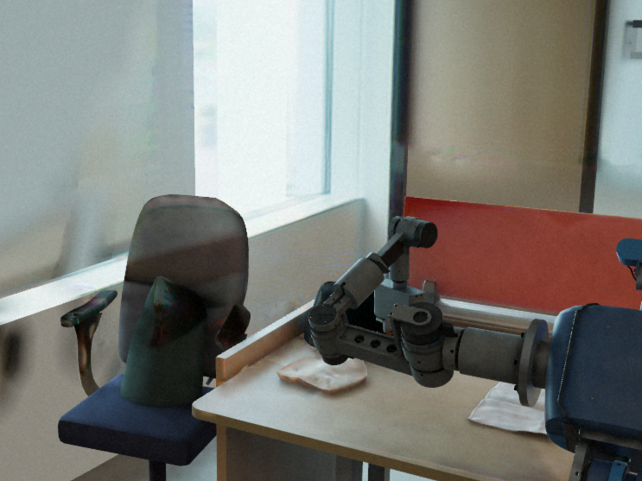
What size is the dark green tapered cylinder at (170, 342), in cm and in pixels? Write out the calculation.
Physical size ≈ 37.3 cm
Edges: (158, 407), (182, 284)
Size in pixels = √((182 − 158)² + (407 − 284)²) = 125 px
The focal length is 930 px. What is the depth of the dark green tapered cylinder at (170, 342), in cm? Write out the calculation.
Depth = focal length × physical size / size in pixels = 930 × 37.3 / 125 = 277.5 cm
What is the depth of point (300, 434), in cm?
213.0
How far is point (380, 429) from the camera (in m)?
2.151
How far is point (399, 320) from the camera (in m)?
1.830
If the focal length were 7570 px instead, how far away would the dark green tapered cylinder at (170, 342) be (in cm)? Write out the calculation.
Depth = focal length × physical size / size in pixels = 7570 × 37.3 / 125 = 2258.9 cm
